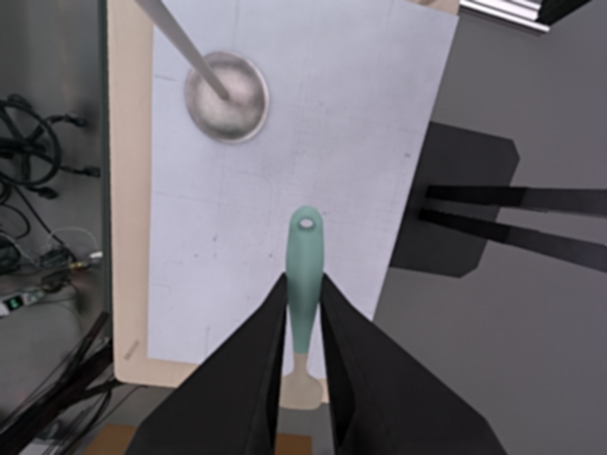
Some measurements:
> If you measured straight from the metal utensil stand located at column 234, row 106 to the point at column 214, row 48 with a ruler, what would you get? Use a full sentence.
The actual distance between the metal utensil stand located at column 234, row 106 and the point at column 214, row 48 is close to 10.3 centimetres.
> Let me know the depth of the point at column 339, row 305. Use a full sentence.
The photo places the point at column 339, row 305 at a depth of 7.1 centimetres.
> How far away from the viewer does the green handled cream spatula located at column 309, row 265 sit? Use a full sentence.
The z-distance from the camera to the green handled cream spatula located at column 309, row 265 is 9.1 centimetres.
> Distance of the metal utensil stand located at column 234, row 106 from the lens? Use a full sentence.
Looking through the camera, the metal utensil stand located at column 234, row 106 is about 34.1 centimetres away.
